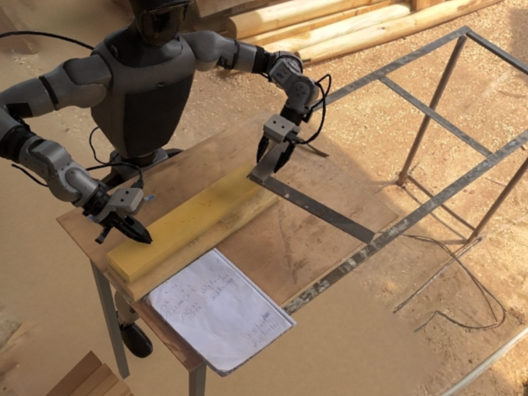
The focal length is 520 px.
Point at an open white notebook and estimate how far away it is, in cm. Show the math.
Pixel: (235, 315)
Edges: (181, 270), (260, 352)
Apparent size = sqrt((260 - 181)^2 + (352 - 270)^2) = 114 px
Real size ≈ 23.5 cm
Depth = focal length * real size / apparent size = 520 * 23.5 / 114 = 107.2 cm
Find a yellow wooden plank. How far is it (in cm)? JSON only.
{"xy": [136, 257], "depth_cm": 100.3}
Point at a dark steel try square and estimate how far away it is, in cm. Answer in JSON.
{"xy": [279, 189], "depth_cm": 111.8}
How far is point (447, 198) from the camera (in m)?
1.335
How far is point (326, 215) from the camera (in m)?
1.104
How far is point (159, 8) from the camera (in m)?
0.917
